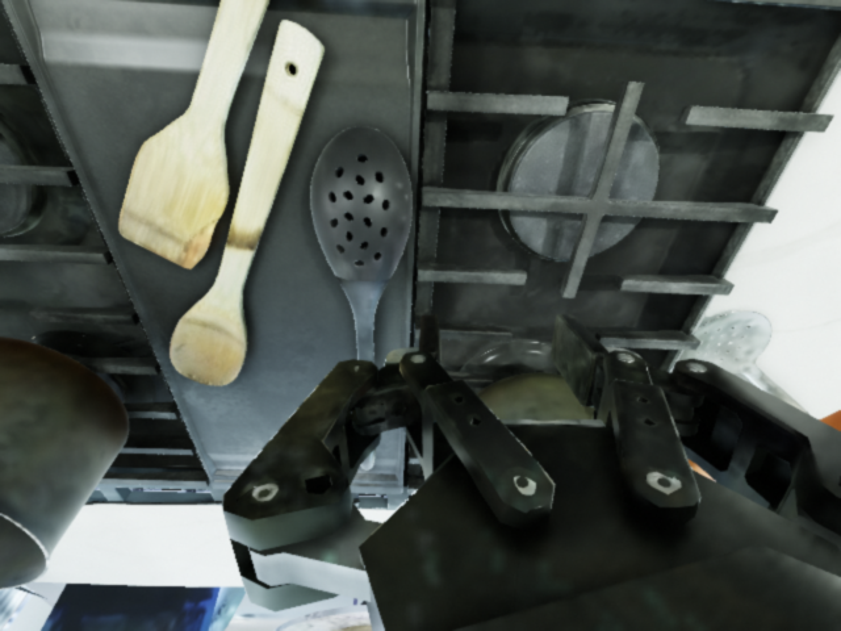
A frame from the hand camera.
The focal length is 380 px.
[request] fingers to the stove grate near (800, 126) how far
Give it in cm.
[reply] That's about 25.0 centimeters.
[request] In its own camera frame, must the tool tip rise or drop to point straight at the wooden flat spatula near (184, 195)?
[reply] Looks like up.
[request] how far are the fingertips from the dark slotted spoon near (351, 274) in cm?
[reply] 13.0 centimeters.
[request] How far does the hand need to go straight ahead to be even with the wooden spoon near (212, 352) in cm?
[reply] About 14.6 centimeters, forward only.
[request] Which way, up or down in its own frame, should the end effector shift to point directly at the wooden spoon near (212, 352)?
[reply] Move the gripper down.
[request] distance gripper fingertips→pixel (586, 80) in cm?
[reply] My estimate: 22.0 centimeters.
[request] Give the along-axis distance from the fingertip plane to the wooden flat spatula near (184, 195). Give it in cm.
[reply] 11.7 centimeters along the approach axis.
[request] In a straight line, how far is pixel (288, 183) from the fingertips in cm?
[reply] 18.6 centimeters away.
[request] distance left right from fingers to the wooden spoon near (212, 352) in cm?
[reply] It's 22.0 centimeters left.
